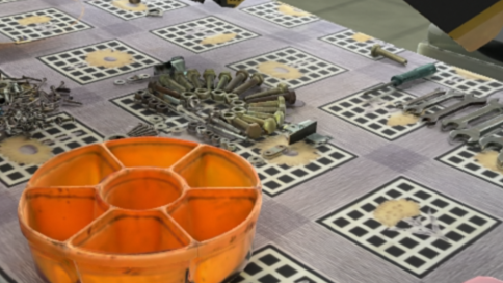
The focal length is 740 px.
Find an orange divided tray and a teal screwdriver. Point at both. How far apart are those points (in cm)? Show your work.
Orange divided tray: at (110, 245), depth ≈ 58.9 cm
Teal screwdriver: at (430, 67), depth ≈ 102.2 cm
Difference in the image plane ≈ 40.1 cm
Depth difference = 102.2 - 58.9 = 43.3 cm
Total distance = sqrt(difference in the image plane^2 + depth difference^2) = sqrt(40.1^2 + 43.3^2) = 59.0 cm
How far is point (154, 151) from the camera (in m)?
0.71
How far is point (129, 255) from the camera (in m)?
0.53
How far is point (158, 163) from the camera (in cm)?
71.6
